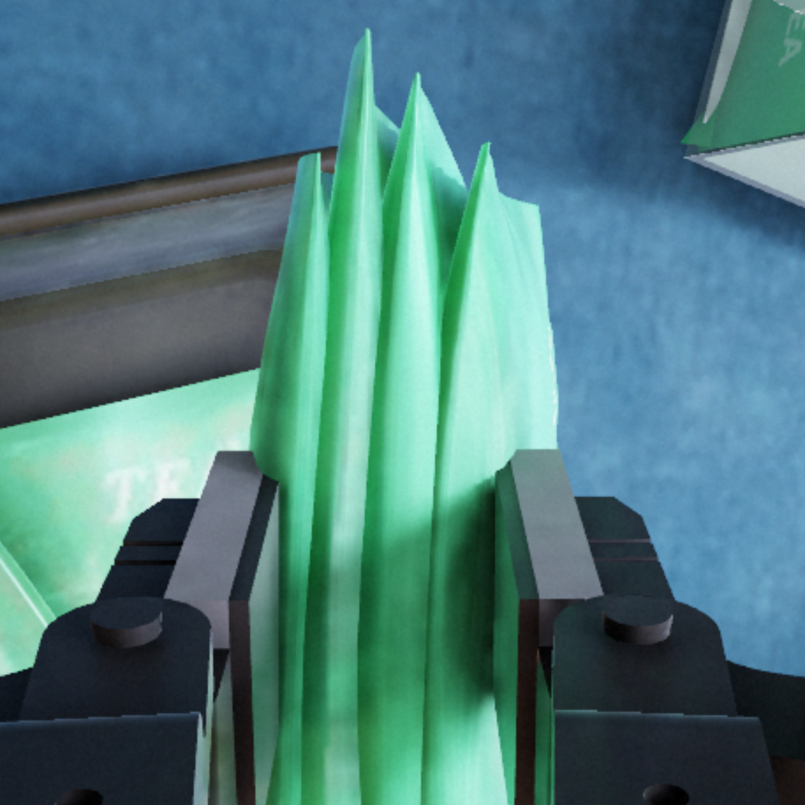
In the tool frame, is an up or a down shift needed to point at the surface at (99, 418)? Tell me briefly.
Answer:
Move the gripper down.
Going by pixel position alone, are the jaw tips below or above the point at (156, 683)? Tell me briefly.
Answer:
The jaw tips appear above the point at (156, 683) in the shot.
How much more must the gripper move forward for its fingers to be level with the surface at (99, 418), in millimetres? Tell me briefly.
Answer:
About 155mm.
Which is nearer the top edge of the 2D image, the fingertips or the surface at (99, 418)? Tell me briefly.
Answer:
The surface at (99, 418) is closer to the top edge than the fingertips.
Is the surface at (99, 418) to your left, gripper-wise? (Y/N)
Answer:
Y.
